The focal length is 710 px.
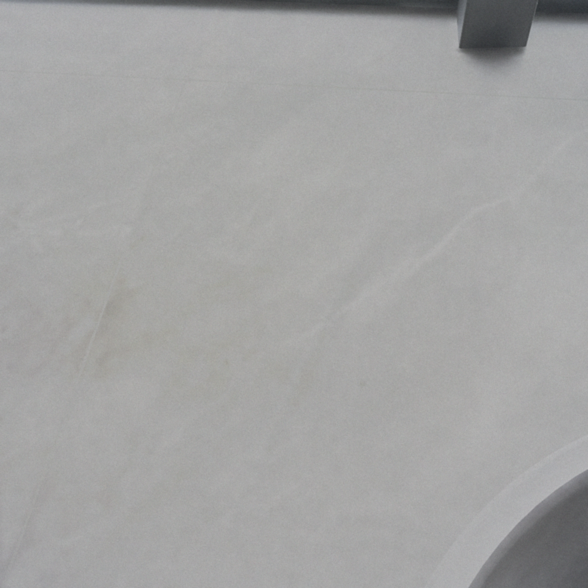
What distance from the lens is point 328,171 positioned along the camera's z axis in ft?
1.995

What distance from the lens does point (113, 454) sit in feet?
1.493

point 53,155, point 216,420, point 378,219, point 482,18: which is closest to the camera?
point 216,420

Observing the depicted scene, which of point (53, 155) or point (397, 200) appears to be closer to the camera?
point (397, 200)

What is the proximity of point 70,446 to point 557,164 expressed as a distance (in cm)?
44.8

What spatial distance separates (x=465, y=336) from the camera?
1.641ft

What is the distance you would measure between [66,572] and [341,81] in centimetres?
49.0

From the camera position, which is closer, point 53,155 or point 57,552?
point 57,552

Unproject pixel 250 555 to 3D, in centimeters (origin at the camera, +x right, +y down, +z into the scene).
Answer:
(-2.6, 15.2, 41.3)

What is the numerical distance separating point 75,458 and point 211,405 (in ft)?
0.304

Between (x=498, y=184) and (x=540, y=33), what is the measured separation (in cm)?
23.6

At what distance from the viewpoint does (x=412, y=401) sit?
1.545 ft

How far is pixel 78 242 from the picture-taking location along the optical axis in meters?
0.568

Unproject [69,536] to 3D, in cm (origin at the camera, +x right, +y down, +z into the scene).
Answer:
(-13.4, 14.5, 42.4)

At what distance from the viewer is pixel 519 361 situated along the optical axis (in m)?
0.486

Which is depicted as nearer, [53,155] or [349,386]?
[349,386]

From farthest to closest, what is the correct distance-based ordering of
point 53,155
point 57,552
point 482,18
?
point 482,18 > point 53,155 > point 57,552

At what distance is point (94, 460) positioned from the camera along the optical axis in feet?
1.485

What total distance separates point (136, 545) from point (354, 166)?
1.157ft

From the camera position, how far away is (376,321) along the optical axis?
1.677 ft

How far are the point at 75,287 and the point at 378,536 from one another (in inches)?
11.35

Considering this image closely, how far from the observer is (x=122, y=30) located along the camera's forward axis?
0.755 metres

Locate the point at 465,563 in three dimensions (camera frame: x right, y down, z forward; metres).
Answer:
(0.041, 0.063, 0.167)
